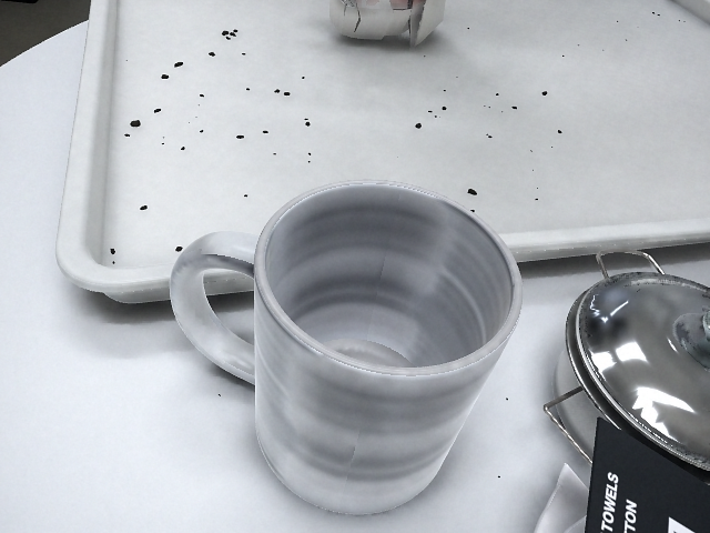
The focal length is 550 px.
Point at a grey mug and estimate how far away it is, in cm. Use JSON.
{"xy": [436, 282], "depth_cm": 21.4}
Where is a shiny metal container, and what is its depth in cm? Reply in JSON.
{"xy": [577, 328], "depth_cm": 22.7}
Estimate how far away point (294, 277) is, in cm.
20.5
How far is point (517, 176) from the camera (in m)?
0.37
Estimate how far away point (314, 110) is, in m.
0.39
